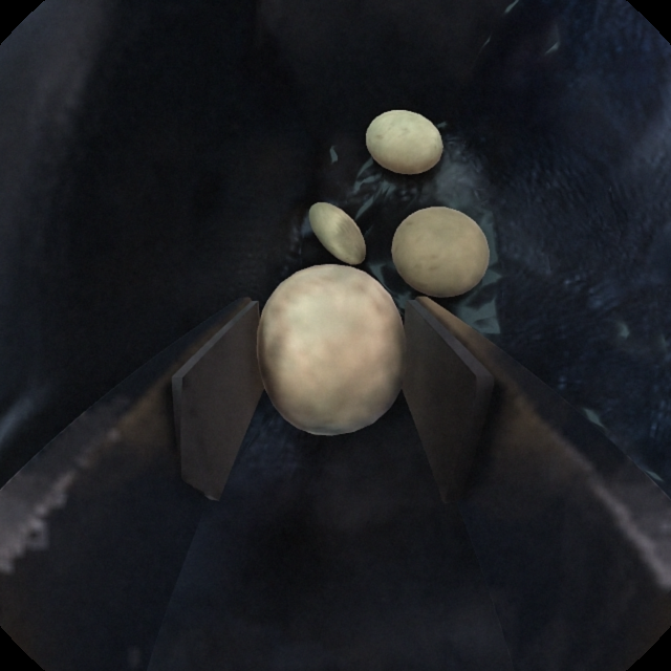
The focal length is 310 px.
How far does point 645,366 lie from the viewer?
0.068m

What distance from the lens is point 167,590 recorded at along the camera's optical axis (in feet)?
0.098

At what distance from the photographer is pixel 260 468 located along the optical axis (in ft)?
0.351

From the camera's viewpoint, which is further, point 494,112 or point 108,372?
point 494,112

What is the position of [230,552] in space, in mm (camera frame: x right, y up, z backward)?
(-36, -74, -82)

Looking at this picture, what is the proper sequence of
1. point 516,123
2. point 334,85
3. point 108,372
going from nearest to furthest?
point 108,372, point 516,123, point 334,85

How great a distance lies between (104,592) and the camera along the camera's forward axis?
18 millimetres

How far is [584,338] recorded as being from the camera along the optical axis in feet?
0.292

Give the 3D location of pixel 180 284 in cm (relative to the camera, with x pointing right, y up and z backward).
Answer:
(-4.9, 1.6, -8.8)

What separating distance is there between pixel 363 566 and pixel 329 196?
15.5 cm

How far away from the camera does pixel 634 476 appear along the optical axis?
0.68 inches

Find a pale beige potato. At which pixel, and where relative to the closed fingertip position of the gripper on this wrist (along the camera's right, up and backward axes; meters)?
[326, 336], offset (-0.001, 0.002, 0.020)

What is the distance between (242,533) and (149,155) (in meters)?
0.125

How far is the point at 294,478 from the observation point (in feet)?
0.333

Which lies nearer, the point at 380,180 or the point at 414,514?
the point at 414,514

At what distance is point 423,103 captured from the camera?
0.373ft

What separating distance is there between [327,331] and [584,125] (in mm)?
120

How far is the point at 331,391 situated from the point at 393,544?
57 millimetres
